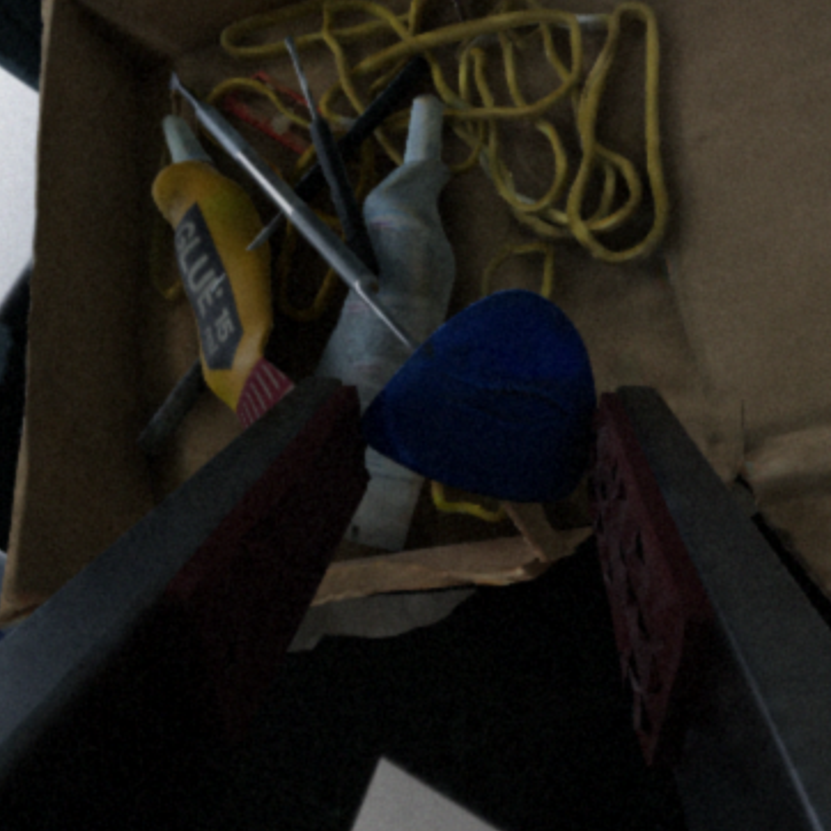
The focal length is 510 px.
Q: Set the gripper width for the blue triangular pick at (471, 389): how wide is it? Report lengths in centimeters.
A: Roughly 2.7 cm.
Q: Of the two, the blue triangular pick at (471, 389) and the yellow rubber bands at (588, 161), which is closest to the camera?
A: The blue triangular pick.
